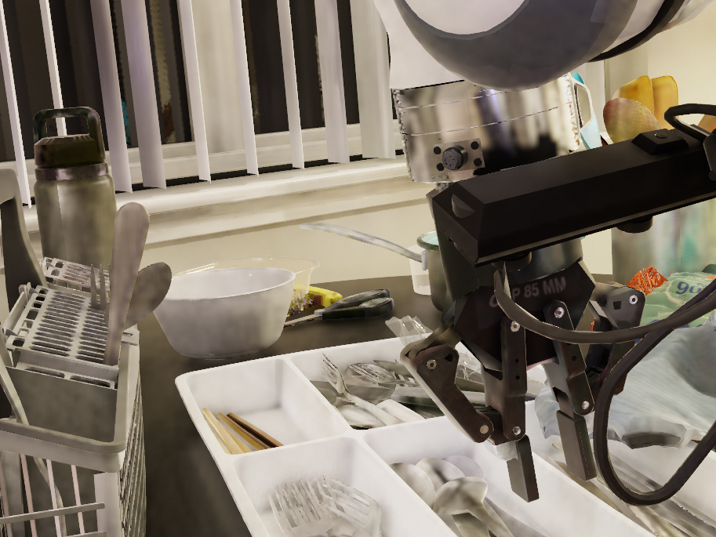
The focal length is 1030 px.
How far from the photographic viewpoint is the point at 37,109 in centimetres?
148.6

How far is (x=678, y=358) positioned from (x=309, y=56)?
43.40 inches

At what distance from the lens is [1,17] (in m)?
1.314

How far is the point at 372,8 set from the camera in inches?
65.43

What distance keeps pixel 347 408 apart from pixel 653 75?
1.388m

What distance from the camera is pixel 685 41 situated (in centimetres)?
205.6

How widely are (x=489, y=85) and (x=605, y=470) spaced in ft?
0.486

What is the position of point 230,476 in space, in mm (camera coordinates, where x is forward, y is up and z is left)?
(673, -135, 82)

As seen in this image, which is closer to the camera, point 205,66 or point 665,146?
point 665,146

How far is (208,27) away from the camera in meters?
1.587

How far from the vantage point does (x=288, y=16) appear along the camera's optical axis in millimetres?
1579

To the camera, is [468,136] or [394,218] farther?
[394,218]

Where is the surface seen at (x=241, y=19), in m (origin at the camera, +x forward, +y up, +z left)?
(1.543, 0.369, 0.173)

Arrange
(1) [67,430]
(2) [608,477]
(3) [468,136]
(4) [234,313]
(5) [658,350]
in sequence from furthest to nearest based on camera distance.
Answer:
(4) [234,313]
(5) [658,350]
(1) [67,430]
(3) [468,136]
(2) [608,477]

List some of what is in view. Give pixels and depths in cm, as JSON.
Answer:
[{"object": "white bowl", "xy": [241, 298], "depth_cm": 107.0}, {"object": "spoon", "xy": [452, 502], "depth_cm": 65.9}, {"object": "scissors", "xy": [360, 302], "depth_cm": 128.8}]

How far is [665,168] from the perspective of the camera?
1.462 ft

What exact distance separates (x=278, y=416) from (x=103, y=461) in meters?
0.413

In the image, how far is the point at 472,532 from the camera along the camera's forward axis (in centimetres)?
63.5
